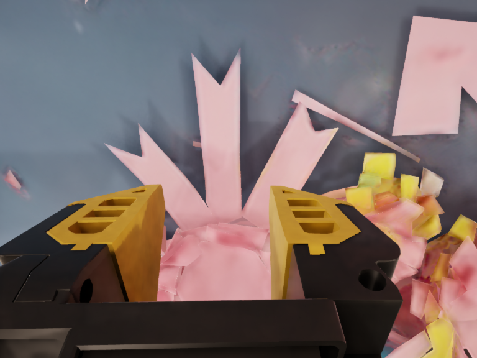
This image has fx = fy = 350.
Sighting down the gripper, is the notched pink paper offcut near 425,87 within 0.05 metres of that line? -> no
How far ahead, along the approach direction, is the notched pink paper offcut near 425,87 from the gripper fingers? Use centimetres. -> About 6.7 centimetres along the axis.
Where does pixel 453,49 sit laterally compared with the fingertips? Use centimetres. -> Just about 11.7 centimetres right.
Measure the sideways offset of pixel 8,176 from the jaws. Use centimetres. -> That's 14.8 centimetres left.
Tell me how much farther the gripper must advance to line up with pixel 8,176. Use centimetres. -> Approx. 8.3 centimetres.
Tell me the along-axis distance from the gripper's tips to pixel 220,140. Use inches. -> 2.7 inches.
